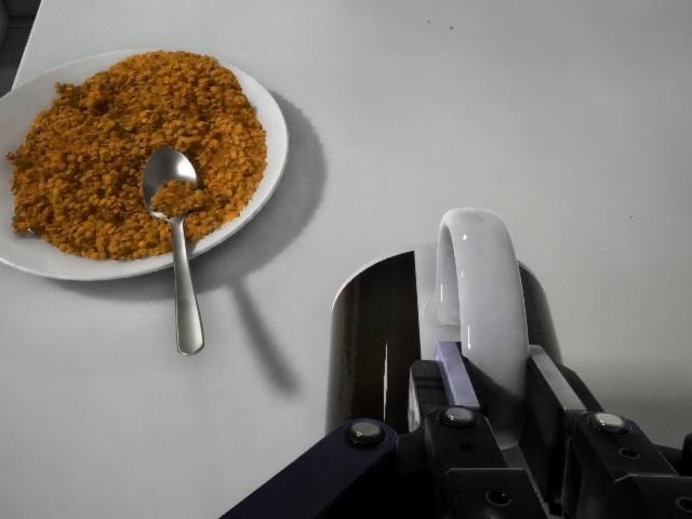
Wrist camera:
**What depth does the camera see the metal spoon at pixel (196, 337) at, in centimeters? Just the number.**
26.9

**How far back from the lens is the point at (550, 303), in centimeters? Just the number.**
32.3

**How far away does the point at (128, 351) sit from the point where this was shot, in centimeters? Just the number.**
30.3

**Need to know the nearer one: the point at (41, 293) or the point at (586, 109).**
point at (41, 293)

